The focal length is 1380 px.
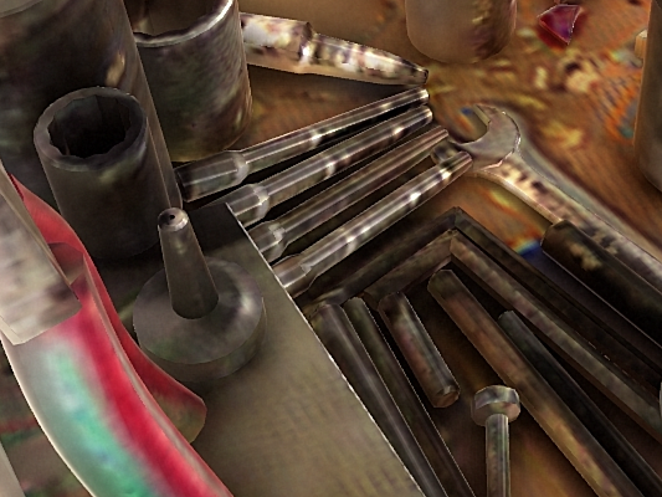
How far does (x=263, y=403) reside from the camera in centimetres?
23.7

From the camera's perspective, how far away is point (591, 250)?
300 millimetres

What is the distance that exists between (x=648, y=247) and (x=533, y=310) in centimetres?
3.5

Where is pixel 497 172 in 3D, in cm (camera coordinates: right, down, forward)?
(3.9, -1.8, 32.3)

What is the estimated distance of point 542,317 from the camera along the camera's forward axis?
0.293 meters

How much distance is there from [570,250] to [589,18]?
0.271ft

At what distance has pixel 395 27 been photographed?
0.360 m

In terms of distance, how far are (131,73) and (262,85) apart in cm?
7.4

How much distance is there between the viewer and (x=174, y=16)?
1.110ft

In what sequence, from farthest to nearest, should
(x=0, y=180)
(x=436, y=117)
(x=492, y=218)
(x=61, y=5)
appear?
(x=436, y=117) → (x=492, y=218) → (x=61, y=5) → (x=0, y=180)

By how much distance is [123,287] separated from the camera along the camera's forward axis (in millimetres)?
255

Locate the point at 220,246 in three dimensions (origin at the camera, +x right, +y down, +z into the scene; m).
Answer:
(-0.021, 0.000, 0.260)

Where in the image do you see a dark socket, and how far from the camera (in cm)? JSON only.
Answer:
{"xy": [114, 179], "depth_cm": 24.3}

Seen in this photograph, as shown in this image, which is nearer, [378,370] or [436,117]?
[378,370]

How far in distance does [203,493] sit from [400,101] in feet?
0.619

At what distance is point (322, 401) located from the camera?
23.7 centimetres

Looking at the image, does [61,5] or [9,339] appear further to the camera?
[61,5]

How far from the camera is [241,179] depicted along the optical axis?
0.326 metres
